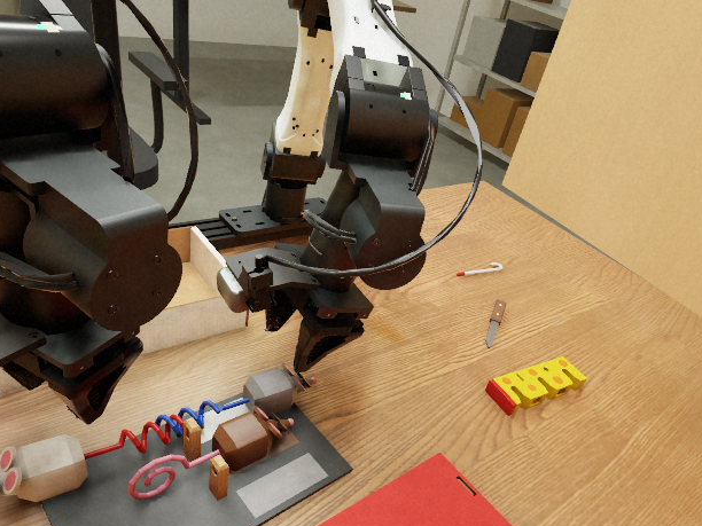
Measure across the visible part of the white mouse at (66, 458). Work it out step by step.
True size ≈ 4.8 cm
Edge pixels: (61, 435), (74, 489)
Apparent size = √((74 - 61)² + (489 - 435)²) = 56 px
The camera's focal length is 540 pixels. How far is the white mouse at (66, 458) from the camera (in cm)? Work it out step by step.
Distance from the camera = focal length · true size / apparent size = 540 · 4.8 / 56 = 46.3 cm
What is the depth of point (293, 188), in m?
0.831
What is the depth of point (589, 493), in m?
0.604
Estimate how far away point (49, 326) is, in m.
0.350
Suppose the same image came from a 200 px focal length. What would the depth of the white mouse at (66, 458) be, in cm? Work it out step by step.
Distance from the camera = focal length · true size / apparent size = 200 · 4.8 / 56 = 17.1 cm
